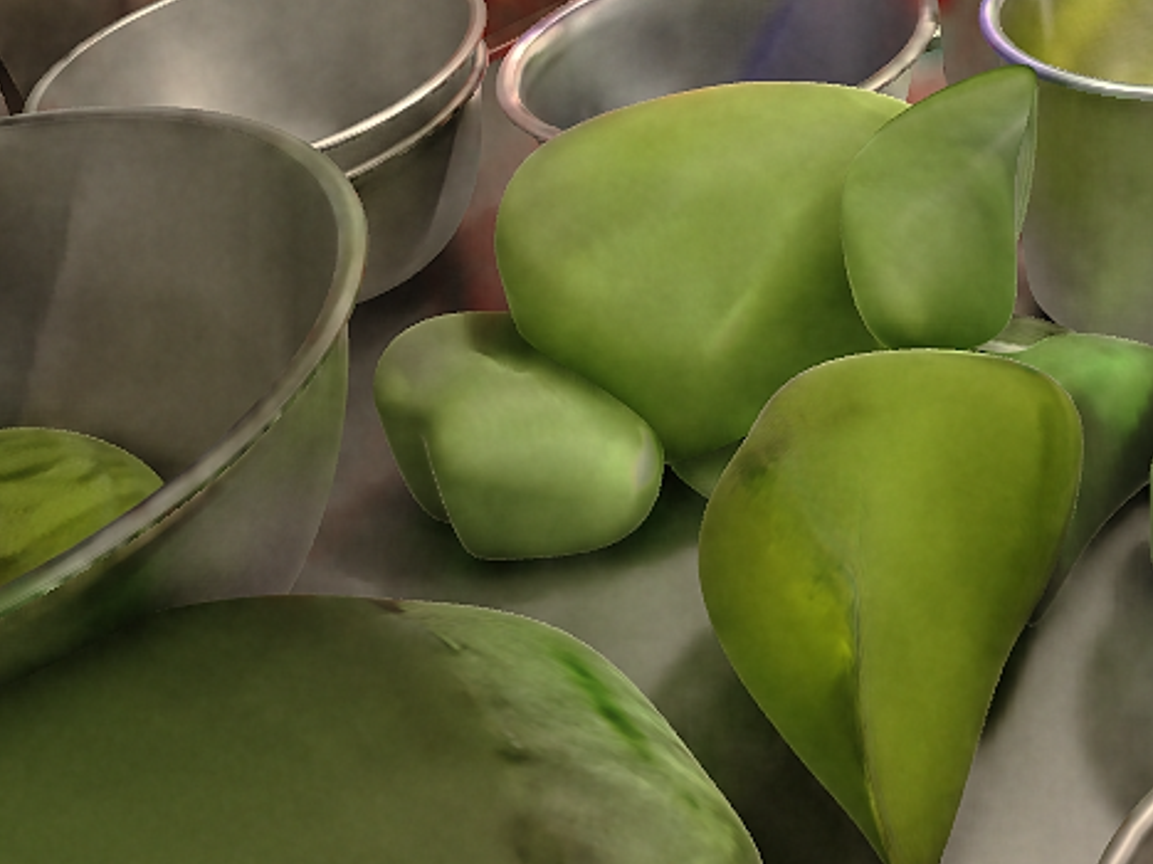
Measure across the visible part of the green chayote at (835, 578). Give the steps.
True span ≈ 7.9 cm
Edge pixels: (701, 526), (1011, 647)
Span in the image = √((1011 - 701)² + (647 - 526)²) = 333 px
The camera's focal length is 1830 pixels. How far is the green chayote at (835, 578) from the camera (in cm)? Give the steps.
Distance = focal length × true span / span in the image = 1830 × 7.9 / 333 = 43.4 cm
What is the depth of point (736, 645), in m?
0.44
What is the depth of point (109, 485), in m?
0.58
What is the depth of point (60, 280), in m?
0.64
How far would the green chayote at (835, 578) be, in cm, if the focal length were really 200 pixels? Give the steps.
Distance = focal length × true span / span in the image = 200 × 7.9 / 333 = 4.7 cm
